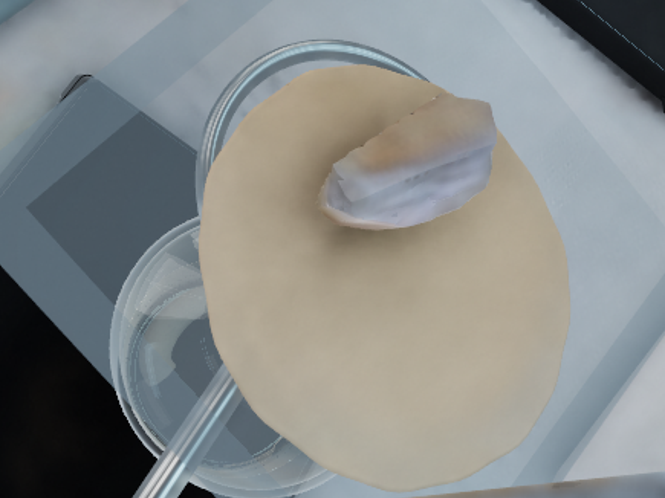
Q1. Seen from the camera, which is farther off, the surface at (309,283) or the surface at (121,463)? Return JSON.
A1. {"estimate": "surface at (121,463)"}

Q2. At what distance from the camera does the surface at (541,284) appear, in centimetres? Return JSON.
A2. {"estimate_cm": 23}

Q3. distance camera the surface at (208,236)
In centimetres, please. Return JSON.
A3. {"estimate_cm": 20}

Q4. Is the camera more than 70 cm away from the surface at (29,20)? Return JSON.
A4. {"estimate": false}

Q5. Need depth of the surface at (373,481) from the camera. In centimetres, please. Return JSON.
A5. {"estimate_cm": 20}

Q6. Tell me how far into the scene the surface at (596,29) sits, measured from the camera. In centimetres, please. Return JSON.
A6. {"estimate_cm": 44}

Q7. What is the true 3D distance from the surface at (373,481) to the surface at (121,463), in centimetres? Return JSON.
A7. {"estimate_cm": 13}

